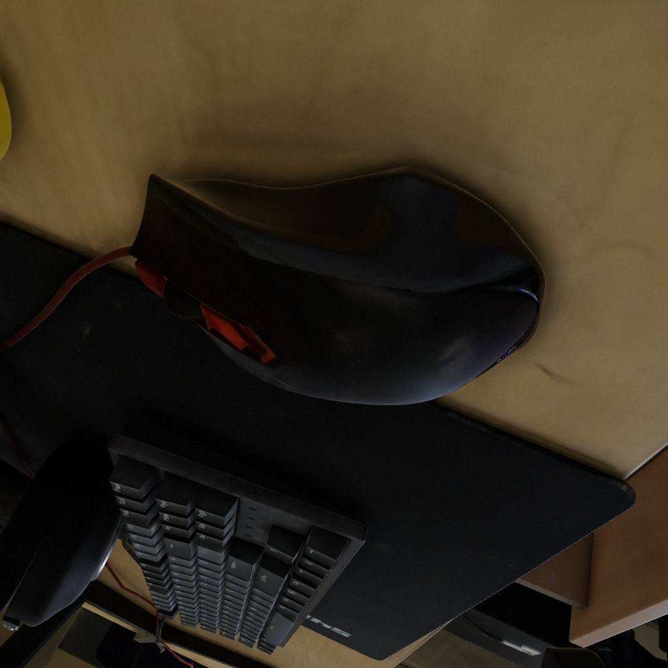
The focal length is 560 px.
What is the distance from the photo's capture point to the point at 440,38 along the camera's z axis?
11.3 cm

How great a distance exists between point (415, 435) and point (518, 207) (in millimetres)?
107

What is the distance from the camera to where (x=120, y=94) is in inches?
6.02

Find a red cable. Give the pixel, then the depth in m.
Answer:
(42, 316), 0.245 m

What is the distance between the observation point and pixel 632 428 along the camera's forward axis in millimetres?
174

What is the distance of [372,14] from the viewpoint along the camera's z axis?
11.4 centimetres

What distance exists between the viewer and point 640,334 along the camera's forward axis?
0.482ft

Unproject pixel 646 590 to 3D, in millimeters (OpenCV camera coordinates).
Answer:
(205, 168, 366)

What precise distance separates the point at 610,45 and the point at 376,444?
0.539ft

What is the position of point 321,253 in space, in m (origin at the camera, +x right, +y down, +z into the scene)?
(-0.003, -0.018, 0.127)

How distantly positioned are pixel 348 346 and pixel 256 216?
40mm

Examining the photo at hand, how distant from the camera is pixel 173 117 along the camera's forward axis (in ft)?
0.498

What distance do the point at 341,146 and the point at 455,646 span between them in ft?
6.507

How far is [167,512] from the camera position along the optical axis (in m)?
0.280

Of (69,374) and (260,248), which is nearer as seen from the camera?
(260,248)

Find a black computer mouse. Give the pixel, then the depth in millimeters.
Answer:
[308, 276], 128 millimeters

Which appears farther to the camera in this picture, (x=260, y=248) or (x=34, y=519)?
(x=34, y=519)

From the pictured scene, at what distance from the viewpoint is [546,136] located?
0.119 m

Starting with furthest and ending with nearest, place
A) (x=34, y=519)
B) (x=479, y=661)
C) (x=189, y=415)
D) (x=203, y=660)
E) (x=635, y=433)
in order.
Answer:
(x=479, y=661) > (x=203, y=660) > (x=34, y=519) > (x=189, y=415) > (x=635, y=433)
